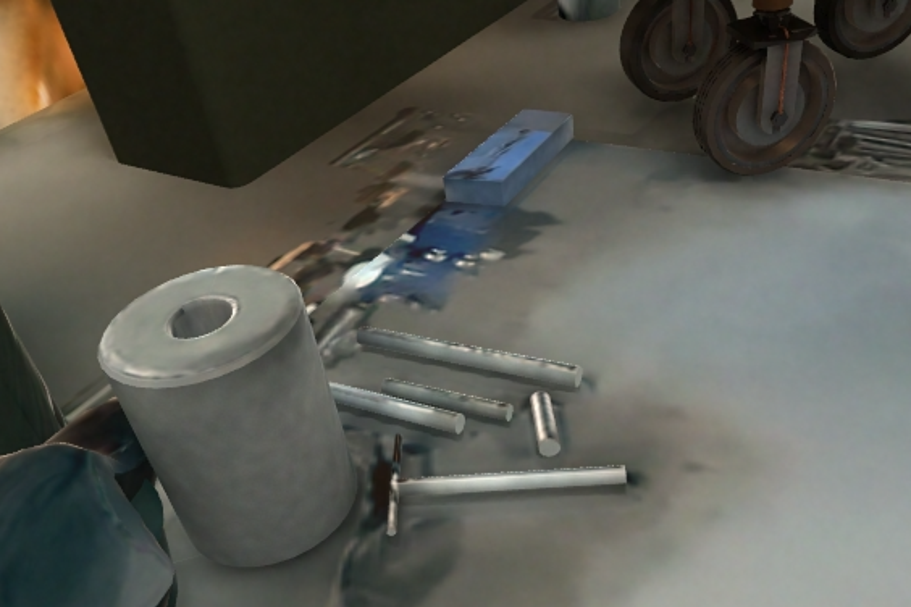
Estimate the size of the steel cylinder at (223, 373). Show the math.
Physical span ≈ 26.5 cm
Edges: (176, 279), (310, 548)
Span in pixels = sqrt((310 - 176)^2 + (548 - 279)^2) = 301 px
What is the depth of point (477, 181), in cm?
119.6
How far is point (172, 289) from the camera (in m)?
0.745
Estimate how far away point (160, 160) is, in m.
1.485
